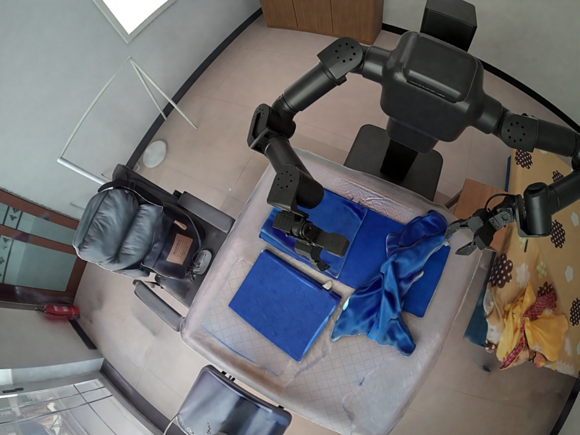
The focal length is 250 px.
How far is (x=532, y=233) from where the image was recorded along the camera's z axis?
1.411ft

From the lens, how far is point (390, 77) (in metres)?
0.51

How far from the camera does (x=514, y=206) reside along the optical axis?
0.47 metres

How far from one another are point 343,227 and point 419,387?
69.1 centimetres

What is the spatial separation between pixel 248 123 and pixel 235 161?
0.38 meters

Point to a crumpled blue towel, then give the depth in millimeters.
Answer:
(415, 240), 823 millimeters

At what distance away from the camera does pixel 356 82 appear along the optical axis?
6.538ft

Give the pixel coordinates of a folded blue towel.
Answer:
(288, 303)

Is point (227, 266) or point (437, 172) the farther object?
point (437, 172)

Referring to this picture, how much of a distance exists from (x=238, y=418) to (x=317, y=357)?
0.43 m

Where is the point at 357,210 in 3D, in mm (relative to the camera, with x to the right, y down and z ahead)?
(253, -24, 916)

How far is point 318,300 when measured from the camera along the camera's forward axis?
0.85 meters

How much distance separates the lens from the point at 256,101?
2098 millimetres

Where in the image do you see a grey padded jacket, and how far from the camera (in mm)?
(114,212), 886 mm

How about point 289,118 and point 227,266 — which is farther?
point 227,266

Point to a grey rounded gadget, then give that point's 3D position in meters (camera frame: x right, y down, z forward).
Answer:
[200, 269], at (-0.459, 0.266, 1.218)

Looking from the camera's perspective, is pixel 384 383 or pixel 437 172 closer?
pixel 384 383

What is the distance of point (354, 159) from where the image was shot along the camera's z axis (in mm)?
1432

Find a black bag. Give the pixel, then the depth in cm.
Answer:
(171, 260), 109.0 cm

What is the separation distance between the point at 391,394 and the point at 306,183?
810mm

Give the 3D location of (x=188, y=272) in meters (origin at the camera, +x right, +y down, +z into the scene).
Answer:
(-0.537, 0.292, 1.241)

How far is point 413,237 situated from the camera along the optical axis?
826 mm

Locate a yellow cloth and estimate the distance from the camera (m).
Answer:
(541, 339), 0.770 m
